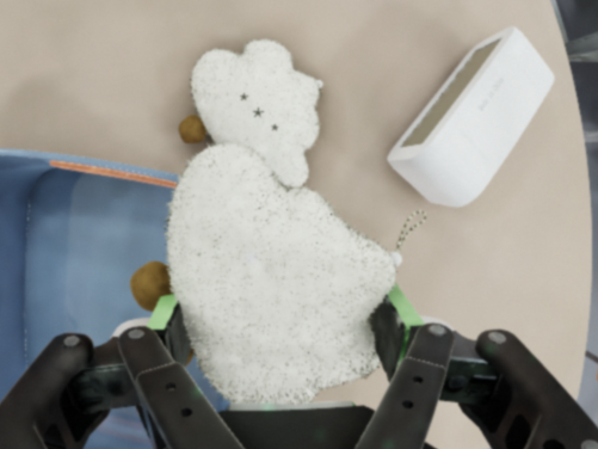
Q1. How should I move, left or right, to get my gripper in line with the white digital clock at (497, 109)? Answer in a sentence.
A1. In this image, the white digital clock at (497, 109) sits on the gripper's right.

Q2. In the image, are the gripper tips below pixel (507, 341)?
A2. No.

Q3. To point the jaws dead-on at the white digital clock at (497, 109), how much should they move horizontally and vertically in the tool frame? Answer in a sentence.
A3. To line the gripper up with the white digital clock at (497, 109) in its own frame, it should move 13.8 cm to the right and 8.3 cm up.

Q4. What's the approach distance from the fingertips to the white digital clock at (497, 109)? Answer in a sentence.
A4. In the pointing direction, the distance still to close between the jaws and the white digital clock at (497, 109) is 7.5 cm.

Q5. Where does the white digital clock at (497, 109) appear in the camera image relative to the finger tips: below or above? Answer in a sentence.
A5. The white digital clock at (497, 109) appears above the finger tips in the camera image.

